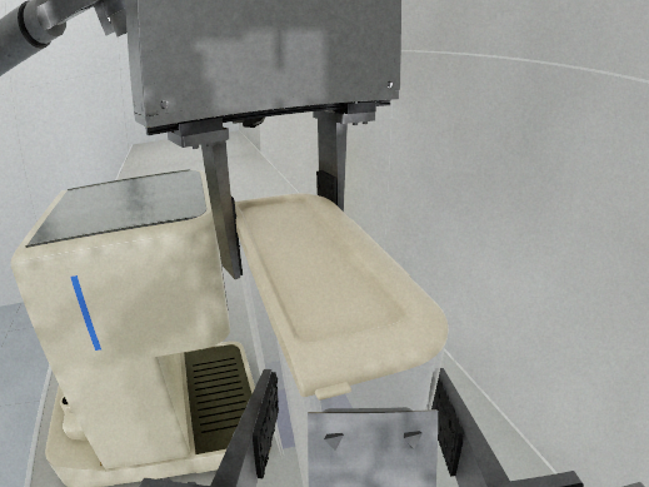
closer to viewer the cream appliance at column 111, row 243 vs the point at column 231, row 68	point at column 231, row 68
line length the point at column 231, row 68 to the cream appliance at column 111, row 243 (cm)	16.6
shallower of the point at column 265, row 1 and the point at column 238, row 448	point at column 238, row 448
